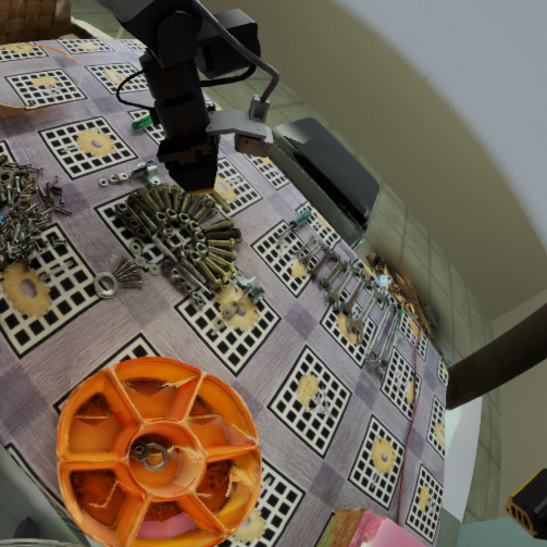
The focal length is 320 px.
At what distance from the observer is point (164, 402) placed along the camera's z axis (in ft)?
1.030

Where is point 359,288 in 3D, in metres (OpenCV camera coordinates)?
(0.181, 0.032, 0.663)

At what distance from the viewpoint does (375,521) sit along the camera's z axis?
306 millimetres

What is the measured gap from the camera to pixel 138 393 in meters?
0.302

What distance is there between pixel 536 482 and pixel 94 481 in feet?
1.201

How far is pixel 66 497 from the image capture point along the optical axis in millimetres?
174

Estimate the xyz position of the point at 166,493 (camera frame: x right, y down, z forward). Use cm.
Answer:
(-9.2, 20.2, 23.5)

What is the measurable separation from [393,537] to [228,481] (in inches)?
9.03

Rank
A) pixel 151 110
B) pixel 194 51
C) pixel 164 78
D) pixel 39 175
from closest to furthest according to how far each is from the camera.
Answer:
pixel 194 51
pixel 164 78
pixel 151 110
pixel 39 175

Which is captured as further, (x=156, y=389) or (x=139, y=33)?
(x=156, y=389)

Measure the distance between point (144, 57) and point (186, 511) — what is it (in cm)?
47.0

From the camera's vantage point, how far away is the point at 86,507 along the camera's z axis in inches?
8.14

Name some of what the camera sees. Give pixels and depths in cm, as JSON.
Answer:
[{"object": "orange divided tray", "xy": [185, 399], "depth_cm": 29.6}]

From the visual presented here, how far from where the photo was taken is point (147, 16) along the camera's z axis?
7.26 inches

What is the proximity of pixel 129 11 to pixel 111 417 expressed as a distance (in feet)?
1.196

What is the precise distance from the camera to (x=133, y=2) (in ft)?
0.541

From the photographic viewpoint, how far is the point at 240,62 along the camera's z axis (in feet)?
0.977

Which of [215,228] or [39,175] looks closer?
[39,175]
